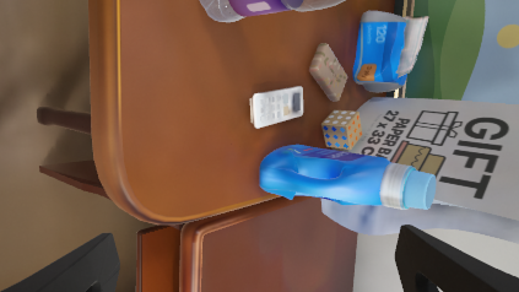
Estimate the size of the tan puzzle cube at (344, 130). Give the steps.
Actual size ≈ 7.5 cm
Edge pixels: (322, 130), (361, 130)
Size in the image = 361 - 322 = 39 px
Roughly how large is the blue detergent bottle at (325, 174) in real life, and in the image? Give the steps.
Actual size ≈ 20.8 cm
Edge pixels: (259, 168), (405, 183)
Size in the image = sqrt((405 - 259)^2 + (183 - 168)^2) = 147 px
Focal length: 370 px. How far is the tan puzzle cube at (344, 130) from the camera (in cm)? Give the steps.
Distance = focal length * actual size / size in the image = 370 * 7.5 / 39 = 71.2 cm
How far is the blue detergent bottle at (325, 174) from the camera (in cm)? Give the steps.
Distance = focal length * actual size / size in the image = 370 * 20.8 / 147 = 52.4 cm
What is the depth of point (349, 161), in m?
0.531
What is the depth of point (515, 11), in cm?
74.8
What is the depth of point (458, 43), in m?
0.810
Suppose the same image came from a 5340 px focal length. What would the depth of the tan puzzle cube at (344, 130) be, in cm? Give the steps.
Distance = focal length * actual size / size in the image = 5340 * 7.5 / 39 = 1026.9 cm
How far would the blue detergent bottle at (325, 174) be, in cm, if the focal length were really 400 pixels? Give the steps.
Distance = focal length * actual size / size in the image = 400 * 20.8 / 147 = 56.6 cm
